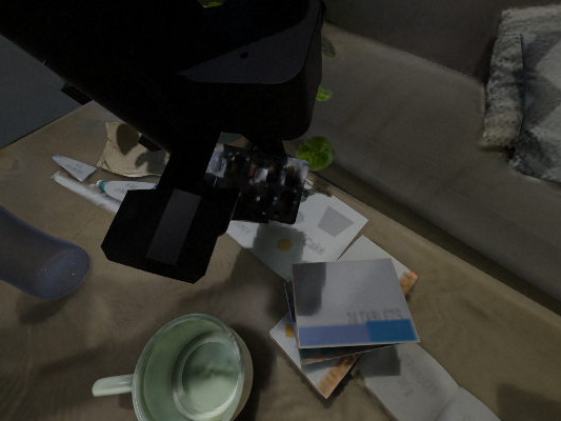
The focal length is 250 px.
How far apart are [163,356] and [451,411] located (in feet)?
0.984

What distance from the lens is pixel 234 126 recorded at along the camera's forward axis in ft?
0.371

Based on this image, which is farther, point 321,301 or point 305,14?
point 321,301

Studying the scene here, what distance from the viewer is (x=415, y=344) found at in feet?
0.969

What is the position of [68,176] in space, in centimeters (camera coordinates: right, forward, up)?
(-39.9, 46.3, 6.4)

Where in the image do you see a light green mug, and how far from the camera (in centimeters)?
(193, 371), 28.5 centimeters

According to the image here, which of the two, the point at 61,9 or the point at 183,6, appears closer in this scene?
the point at 61,9

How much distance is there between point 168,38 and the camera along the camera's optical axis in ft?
0.344

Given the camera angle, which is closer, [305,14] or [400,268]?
[305,14]

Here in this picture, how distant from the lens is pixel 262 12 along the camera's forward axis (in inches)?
4.02

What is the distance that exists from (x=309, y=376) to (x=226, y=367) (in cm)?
10.2

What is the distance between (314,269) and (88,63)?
21.8cm

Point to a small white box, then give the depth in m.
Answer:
(378, 315), 0.222 m

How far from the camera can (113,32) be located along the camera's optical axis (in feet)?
0.298

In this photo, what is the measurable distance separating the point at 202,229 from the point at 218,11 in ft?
0.316

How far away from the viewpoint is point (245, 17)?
0.103m

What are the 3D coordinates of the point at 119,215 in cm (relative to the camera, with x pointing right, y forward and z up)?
(-8.6, 13.2, -0.3)

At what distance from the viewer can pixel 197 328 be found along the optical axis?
284 millimetres

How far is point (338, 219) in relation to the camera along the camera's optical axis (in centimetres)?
39.3

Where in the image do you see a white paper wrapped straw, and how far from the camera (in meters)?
(69, 180), 0.458 meters

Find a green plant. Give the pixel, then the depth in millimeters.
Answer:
[321,155], 370 millimeters
